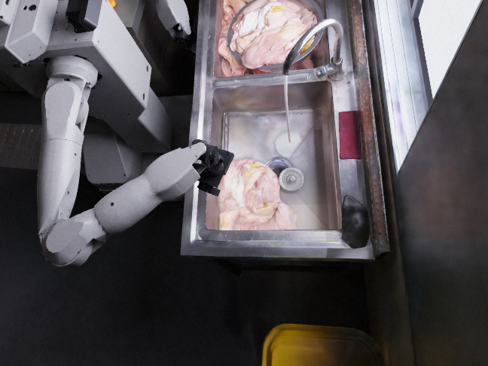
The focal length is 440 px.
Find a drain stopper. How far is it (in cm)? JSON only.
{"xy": [288, 181], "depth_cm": 154.9}
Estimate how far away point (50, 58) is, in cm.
134.0
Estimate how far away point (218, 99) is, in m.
1.62
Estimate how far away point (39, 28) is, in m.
1.25
